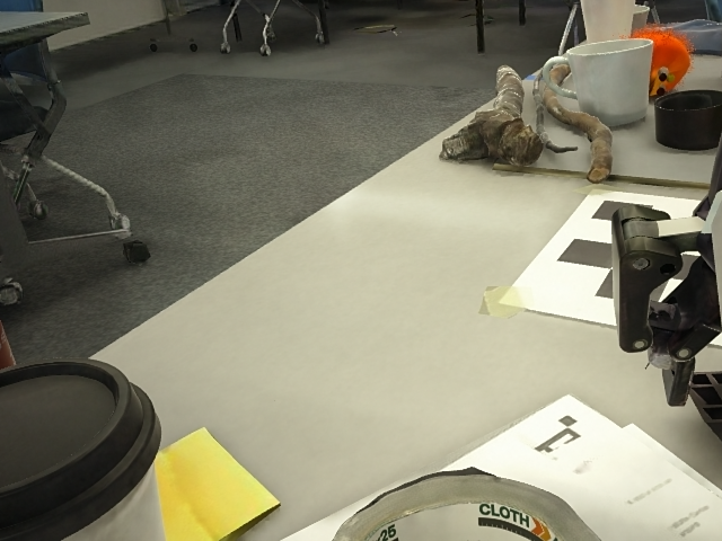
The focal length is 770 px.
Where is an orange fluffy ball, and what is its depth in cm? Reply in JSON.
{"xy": [669, 51], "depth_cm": 86.2}
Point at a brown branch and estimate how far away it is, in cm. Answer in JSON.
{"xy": [604, 153], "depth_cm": 68.7}
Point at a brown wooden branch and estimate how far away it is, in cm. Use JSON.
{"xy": [492, 134], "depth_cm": 73.5}
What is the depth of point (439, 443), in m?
0.392
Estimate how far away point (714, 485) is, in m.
0.352
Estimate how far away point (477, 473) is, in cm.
29.5
